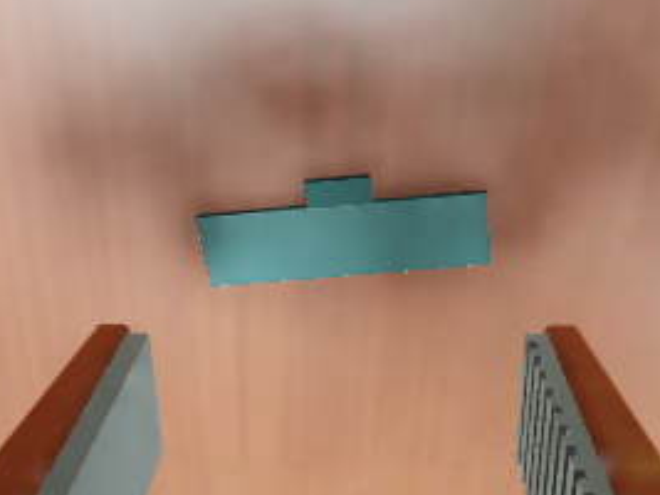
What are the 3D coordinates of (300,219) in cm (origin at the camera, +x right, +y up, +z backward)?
(-0.5, 0.5, -16.3)

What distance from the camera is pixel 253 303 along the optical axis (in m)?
0.18

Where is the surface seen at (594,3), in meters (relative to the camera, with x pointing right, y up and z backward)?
(0.043, 0.039, -0.143)

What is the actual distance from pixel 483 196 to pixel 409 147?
16 mm

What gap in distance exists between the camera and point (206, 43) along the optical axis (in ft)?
0.49

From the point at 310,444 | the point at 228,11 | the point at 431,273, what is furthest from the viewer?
the point at 310,444

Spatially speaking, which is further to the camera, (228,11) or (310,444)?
(310,444)

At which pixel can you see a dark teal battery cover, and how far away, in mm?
[238,256], 167 mm

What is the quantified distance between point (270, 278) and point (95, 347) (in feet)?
0.19

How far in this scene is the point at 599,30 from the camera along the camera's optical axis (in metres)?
0.14

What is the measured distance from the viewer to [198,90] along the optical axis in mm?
153

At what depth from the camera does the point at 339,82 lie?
0.497ft

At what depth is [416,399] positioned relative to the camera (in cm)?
18.8

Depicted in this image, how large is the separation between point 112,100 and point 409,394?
8.5cm

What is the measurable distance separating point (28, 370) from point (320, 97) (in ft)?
0.28

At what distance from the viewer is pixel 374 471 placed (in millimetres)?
199

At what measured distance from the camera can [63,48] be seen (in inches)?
5.92

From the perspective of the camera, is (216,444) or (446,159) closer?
(446,159)
